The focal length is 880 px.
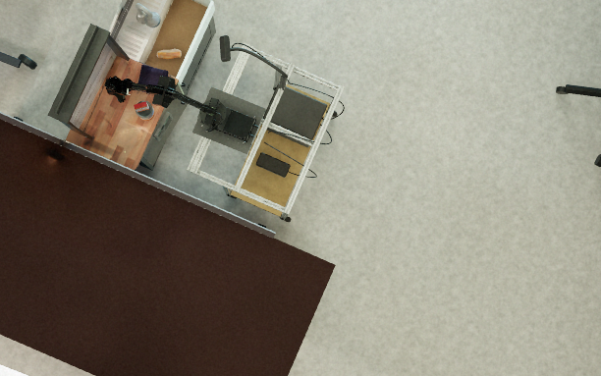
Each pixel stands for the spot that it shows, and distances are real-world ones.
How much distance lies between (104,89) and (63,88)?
0.380 meters

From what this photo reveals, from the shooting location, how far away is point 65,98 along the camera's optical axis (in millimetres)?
3011

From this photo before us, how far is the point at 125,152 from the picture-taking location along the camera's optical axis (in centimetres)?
338.4

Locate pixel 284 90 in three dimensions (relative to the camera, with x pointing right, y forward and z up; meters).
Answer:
(-0.065, 3.542, 0.393)

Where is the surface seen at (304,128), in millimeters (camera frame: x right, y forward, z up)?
(18, 3535, 242)

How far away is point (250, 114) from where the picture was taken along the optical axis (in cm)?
335.0

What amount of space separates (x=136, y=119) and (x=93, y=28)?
0.481m

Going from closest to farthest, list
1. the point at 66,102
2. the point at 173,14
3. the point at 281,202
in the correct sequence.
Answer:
1. the point at 66,102
2. the point at 173,14
3. the point at 281,202

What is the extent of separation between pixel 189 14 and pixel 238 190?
30.20 inches

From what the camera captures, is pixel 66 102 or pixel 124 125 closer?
pixel 66 102

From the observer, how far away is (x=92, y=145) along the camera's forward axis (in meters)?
3.380

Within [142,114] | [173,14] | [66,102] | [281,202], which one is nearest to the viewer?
[66,102]

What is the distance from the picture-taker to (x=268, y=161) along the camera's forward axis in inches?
147.35

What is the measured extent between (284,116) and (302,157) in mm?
308

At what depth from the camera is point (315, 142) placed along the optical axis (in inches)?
132.75

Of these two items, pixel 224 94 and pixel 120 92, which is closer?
pixel 120 92

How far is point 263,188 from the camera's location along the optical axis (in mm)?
3770

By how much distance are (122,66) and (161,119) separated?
0.850ft

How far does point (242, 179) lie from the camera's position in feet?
11.001

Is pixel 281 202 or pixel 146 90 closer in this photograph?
pixel 146 90

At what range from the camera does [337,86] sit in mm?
3414

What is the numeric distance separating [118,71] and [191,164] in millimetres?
470

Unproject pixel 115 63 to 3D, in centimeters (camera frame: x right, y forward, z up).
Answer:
(-71.9, 340.8, 48.5)
